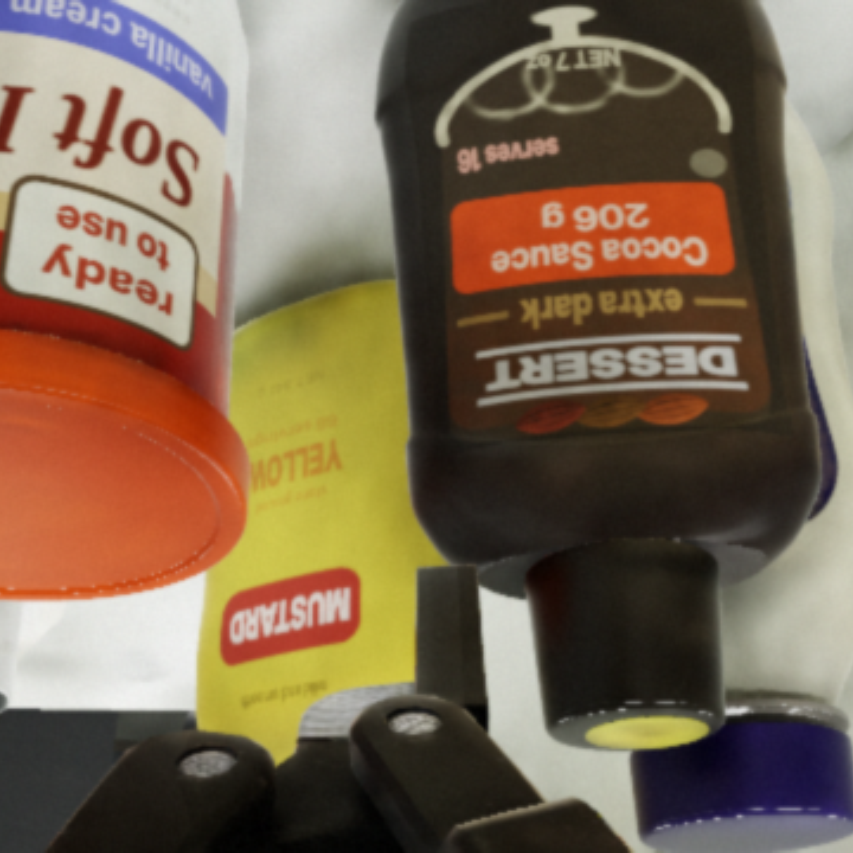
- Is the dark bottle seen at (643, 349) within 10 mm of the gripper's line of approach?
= nope
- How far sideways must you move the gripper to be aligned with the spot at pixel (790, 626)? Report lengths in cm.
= right by 3.1
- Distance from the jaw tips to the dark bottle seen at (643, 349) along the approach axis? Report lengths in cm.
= 6.4
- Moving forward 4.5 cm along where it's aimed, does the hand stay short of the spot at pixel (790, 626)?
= yep
